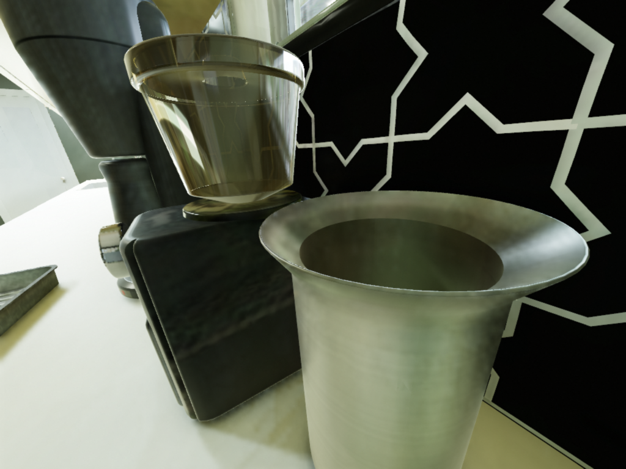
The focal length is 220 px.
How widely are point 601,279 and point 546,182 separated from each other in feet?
0.196

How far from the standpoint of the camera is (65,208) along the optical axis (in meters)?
1.171

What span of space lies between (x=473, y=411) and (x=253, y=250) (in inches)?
5.81

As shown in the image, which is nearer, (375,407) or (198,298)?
(375,407)

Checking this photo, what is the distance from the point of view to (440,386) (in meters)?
0.082

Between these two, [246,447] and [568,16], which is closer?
[568,16]

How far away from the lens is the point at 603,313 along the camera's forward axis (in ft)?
0.412

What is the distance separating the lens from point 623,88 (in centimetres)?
10.2

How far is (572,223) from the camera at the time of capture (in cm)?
12.6

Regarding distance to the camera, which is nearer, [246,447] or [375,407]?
[375,407]

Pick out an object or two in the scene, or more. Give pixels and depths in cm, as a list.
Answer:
- coffee grinder (227,331): 17.2 cm
- metal canister (407,315): 6.8 cm

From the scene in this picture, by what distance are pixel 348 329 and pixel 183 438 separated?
0.203 m

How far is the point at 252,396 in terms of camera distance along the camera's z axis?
20.4 centimetres

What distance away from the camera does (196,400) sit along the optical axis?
0.179 m

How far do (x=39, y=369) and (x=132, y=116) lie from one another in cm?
32.3

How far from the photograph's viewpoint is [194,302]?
0.153 meters

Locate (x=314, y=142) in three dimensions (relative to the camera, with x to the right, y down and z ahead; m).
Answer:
(0.002, -0.112, 0.271)

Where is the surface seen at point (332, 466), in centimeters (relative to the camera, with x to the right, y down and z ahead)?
(1.1, 13.1, 12.6)
